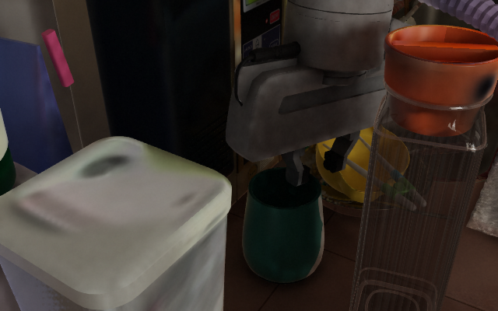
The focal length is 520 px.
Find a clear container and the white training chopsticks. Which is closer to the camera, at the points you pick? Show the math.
Clear container: pixel (422, 199), depth: about 36.0 cm
White training chopsticks: pixel (351, 164), depth: about 59.4 cm
Depths: 36.0 < 59.4
Answer: clear container
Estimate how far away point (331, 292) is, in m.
0.495
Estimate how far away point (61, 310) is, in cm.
26.5
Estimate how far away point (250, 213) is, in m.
0.483
